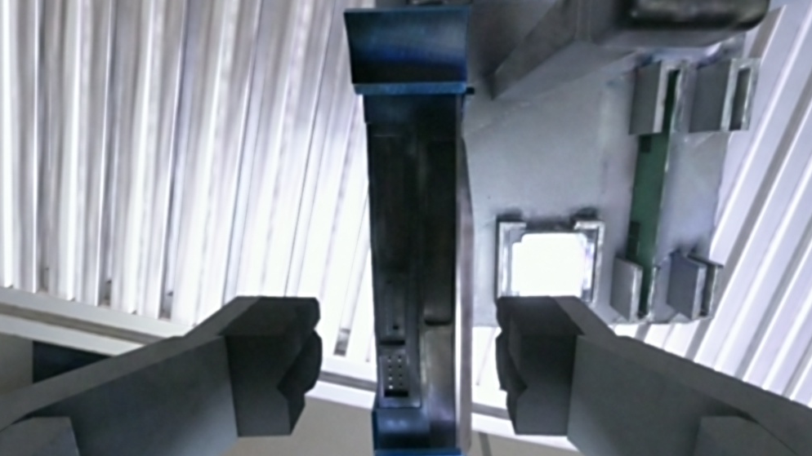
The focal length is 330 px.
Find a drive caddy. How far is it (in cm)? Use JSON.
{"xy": [418, 384], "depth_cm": 6.5}
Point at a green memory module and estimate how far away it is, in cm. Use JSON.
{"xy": [645, 179], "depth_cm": 19.2}
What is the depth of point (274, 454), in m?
1.225
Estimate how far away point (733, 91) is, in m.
0.172
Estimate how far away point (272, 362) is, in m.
0.051
